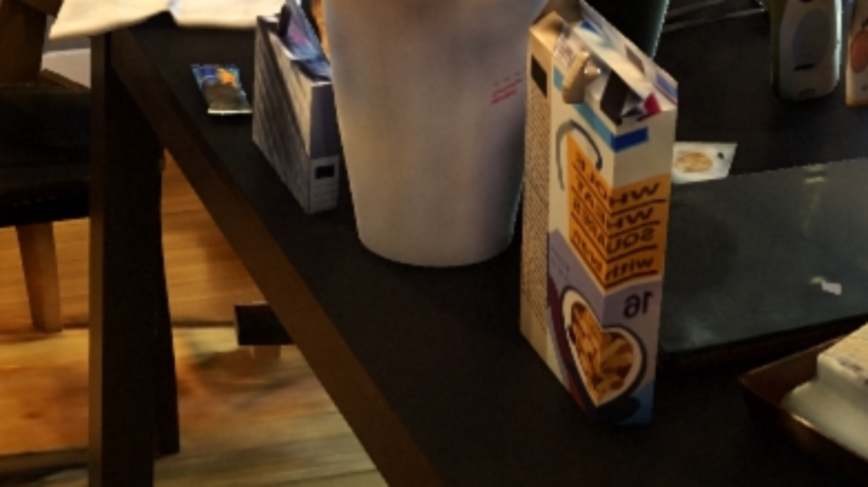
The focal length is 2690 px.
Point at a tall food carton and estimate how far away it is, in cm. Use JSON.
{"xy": [590, 262], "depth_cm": 221.9}
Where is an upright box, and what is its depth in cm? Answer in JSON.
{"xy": [302, 140], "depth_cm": 260.5}
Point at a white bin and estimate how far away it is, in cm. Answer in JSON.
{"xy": [439, 27], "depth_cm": 238.2}
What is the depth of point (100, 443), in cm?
341.6
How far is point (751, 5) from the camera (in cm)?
312.7
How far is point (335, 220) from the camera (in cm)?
260.0
